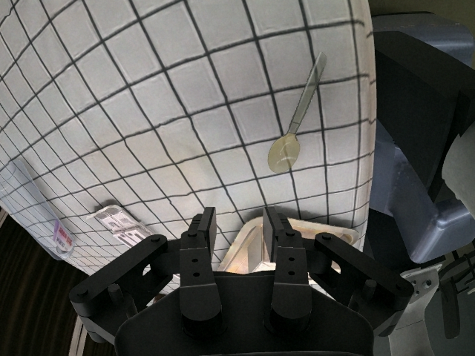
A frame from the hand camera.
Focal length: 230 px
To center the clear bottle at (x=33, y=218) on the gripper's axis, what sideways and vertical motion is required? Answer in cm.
31.1 centimetres to the left and 5.6 centimetres down
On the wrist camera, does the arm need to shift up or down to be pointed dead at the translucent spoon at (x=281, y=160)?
up
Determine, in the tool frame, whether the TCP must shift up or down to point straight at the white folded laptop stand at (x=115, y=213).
down
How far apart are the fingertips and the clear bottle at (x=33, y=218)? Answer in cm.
32.9 centimetres
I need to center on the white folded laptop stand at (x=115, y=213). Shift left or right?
left
